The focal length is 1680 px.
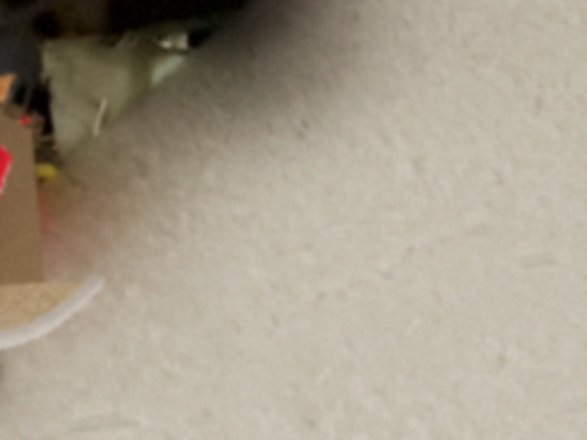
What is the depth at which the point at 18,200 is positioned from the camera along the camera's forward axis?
11.178ft

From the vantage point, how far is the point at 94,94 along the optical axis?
392.6 cm

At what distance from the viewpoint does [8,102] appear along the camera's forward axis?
371.2 centimetres

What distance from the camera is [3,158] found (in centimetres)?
325.8

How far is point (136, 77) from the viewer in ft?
13.167
